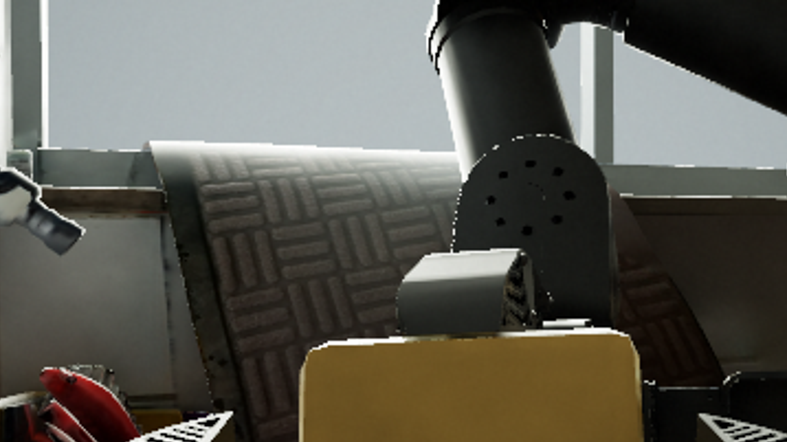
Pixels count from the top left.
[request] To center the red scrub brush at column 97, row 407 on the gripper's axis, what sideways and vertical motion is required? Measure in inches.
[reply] left by 9.5 inches, down by 5.3 inches
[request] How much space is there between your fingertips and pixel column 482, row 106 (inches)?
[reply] 12.5 inches
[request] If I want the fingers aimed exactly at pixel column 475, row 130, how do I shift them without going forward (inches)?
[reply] right by 0.7 inches, up by 2.3 inches
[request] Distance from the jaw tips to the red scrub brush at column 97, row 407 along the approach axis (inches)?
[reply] 13.7 inches
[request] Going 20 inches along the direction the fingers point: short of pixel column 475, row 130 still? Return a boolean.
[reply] false
